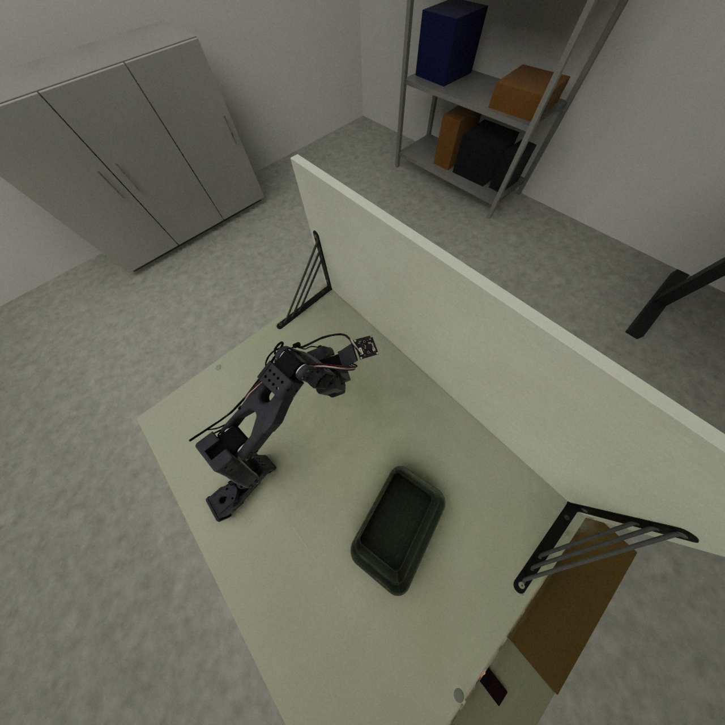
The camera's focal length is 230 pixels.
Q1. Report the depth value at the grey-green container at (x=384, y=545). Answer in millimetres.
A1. 416 millimeters

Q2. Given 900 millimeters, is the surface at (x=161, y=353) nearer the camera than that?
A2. no

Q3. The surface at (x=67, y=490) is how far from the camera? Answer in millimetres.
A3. 1164 millimeters

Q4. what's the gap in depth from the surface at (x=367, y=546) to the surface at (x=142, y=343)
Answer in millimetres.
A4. 1071 millimeters

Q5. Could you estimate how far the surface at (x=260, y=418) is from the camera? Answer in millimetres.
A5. 302 millimeters

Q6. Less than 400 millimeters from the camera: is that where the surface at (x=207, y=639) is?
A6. no

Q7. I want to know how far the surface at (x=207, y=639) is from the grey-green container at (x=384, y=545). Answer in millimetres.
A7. 1156 millimeters

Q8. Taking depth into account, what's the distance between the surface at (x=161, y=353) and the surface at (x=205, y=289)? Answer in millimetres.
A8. 531 millimeters

